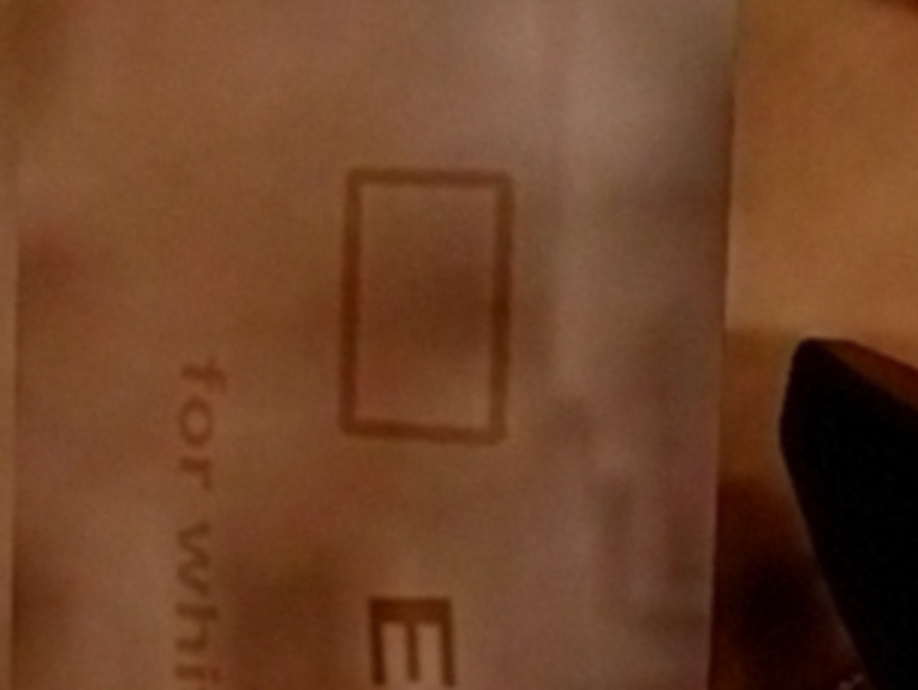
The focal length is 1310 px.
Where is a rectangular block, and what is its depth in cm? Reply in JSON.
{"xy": [362, 384], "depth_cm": 10.4}
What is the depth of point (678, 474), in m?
0.099
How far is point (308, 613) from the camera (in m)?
0.106
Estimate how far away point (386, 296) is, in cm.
10.3
